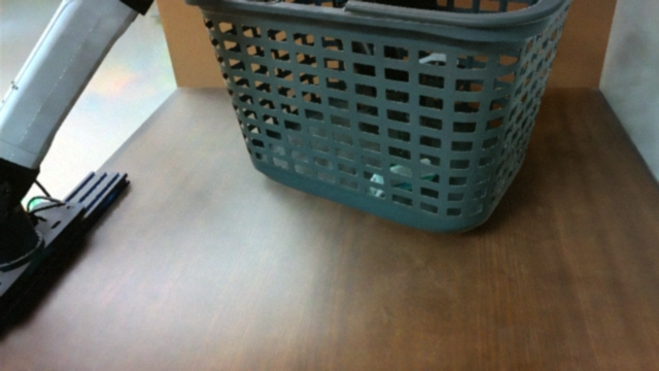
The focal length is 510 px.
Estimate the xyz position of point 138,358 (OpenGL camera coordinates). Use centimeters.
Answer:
(-18.7, -16.9, -50.4)

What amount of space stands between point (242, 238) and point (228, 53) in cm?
22.7

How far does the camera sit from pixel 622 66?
816mm

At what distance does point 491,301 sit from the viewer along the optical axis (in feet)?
1.738

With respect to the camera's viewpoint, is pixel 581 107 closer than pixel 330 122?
No

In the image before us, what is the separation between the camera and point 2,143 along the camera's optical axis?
502mm

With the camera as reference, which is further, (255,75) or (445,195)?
(255,75)

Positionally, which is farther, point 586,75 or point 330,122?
point 586,75

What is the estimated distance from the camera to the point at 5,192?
1.724 ft

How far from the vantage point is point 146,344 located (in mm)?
516

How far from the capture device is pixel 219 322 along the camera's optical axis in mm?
534

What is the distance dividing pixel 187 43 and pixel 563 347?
0.855 meters

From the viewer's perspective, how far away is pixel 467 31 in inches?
16.41

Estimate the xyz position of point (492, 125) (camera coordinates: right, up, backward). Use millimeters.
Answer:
(266, 98, -838)

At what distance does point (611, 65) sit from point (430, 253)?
1.730ft

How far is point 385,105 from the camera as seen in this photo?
0.523 m

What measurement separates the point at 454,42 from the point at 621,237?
13.03 inches
